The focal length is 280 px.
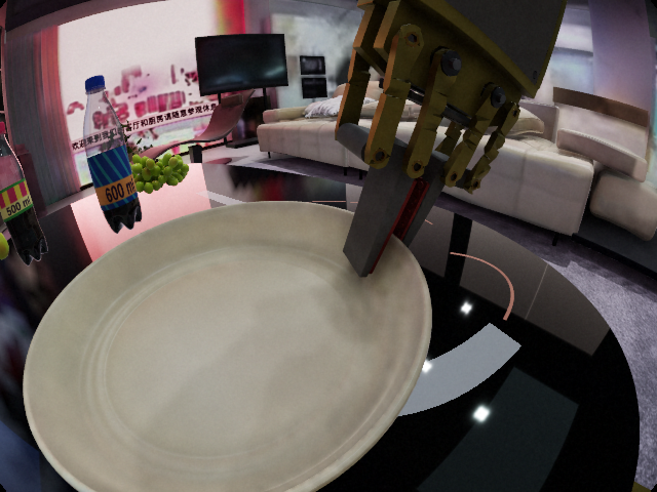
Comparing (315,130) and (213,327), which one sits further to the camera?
(315,130)

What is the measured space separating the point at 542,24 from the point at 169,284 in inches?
10.42

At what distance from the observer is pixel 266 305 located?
146 mm

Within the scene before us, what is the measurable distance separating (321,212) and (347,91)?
0.088 meters

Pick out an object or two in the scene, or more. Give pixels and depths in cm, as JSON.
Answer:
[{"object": "blue cap cola bottle", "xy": [106, 153], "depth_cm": 27.4}, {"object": "red cap cola bottle", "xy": [18, 201], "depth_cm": 23.0}]

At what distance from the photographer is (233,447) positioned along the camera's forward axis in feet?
0.252

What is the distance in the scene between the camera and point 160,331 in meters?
0.129

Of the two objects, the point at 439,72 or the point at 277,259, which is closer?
the point at 439,72

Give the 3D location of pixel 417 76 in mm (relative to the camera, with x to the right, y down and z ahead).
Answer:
(33, -62, 86)

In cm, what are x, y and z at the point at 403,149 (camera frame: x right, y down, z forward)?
(3.0, -3.9, 10.4)

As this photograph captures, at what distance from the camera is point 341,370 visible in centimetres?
10.7

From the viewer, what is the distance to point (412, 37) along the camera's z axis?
73 millimetres

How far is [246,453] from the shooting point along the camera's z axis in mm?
75

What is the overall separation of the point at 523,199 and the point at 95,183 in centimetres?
131.1

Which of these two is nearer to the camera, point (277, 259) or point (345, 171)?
point (277, 259)

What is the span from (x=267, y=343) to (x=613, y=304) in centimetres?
106.9

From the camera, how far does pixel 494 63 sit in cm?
8.6

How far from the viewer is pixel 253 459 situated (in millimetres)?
72
